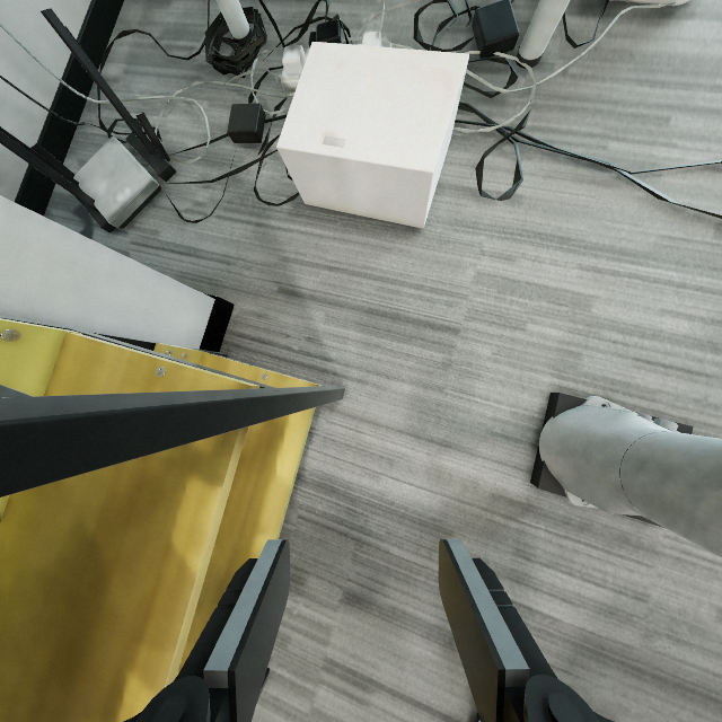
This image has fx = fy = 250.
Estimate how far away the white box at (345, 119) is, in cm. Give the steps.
Real span ≈ 28.7 cm
Endpoints: (289, 107), (449, 143)
Span in pixels = √((449 - 289)² + (143 - 107)²) = 164 px
Depth = focal length · real span / span in pixels = 250 · 28.7 / 164 = 43.8 cm
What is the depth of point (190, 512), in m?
0.23
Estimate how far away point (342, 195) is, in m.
0.51
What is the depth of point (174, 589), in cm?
22.6
